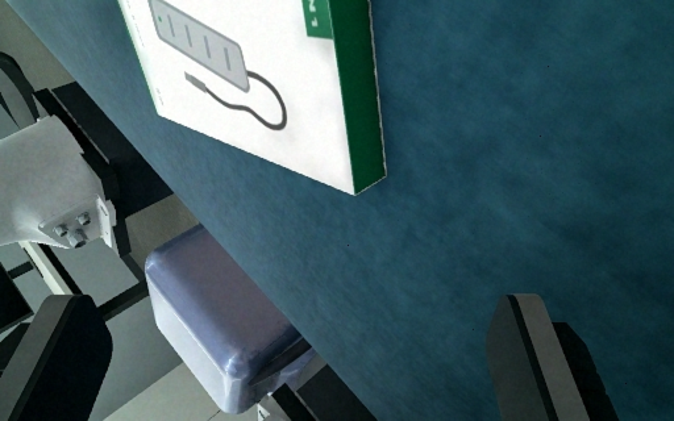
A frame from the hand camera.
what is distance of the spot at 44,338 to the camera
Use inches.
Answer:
4 in
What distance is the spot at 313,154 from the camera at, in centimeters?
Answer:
23 cm
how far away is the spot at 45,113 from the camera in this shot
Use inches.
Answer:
26 in
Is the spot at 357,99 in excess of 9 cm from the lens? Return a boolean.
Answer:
true
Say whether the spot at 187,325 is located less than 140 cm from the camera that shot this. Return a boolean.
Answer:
true
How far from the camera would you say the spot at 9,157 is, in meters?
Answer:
0.59 m
